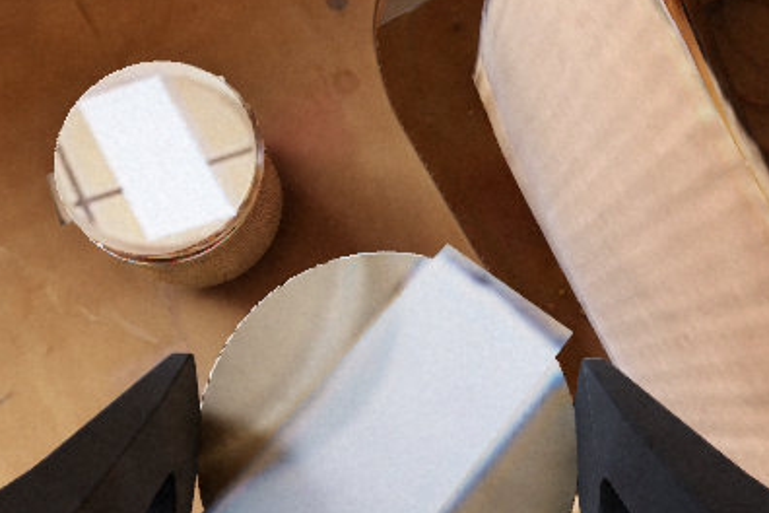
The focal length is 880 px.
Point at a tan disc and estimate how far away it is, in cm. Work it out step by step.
Pixel: (327, 440)
Edges: (200, 442), (576, 442)
Size in the image = 576 − 200 = 376 px
Actual size ≈ 4.9 cm
Distance from the camera = focal length × actual size / size in the image = 880 × 4.9 / 376 = 11.5 cm
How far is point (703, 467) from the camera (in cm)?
8.1
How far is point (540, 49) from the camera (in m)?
0.20
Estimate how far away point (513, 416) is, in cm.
11.5
